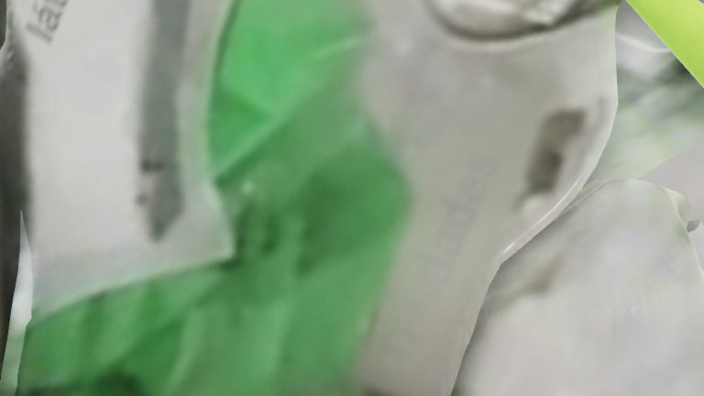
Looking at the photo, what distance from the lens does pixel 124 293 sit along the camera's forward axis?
12.7cm

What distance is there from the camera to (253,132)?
123 mm

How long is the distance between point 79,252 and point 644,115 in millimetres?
114

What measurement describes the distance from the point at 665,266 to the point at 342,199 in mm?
54

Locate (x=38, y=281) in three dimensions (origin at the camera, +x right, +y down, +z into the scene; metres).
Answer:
(-0.062, 0.017, 0.134)

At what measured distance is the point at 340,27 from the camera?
12.3 cm

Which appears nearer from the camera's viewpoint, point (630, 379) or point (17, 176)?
point (630, 379)

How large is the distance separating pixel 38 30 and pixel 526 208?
10.4cm

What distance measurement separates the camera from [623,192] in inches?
4.42

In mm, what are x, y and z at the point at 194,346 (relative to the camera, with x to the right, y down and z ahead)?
(-27, 26, 117)

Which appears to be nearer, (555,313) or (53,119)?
(555,313)

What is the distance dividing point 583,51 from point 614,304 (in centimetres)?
4.2

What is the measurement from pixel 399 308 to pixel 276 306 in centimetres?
2.1

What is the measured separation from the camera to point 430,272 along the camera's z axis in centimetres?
10.9

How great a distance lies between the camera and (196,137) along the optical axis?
12.8 cm

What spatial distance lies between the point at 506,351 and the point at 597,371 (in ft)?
0.047

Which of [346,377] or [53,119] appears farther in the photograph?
[53,119]

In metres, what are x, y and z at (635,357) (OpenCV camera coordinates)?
(0.045, 0.025, 0.109)

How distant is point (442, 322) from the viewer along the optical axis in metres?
0.105

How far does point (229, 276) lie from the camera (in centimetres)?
11.9

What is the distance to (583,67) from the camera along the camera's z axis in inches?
4.49
